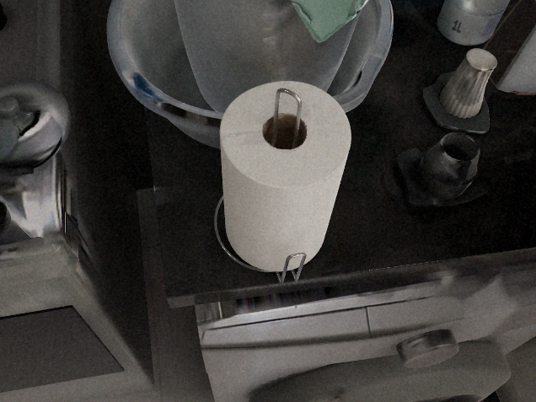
the black hollow fitting at 416,166, width
[centimeters] 9.6 cm
Give me the depth of the white pleated filter at 451,104. [centimeters] 78.3 cm
Give the depth of the round grey cover at 5,129 relative to the camera. [centimeters] 75.2 cm
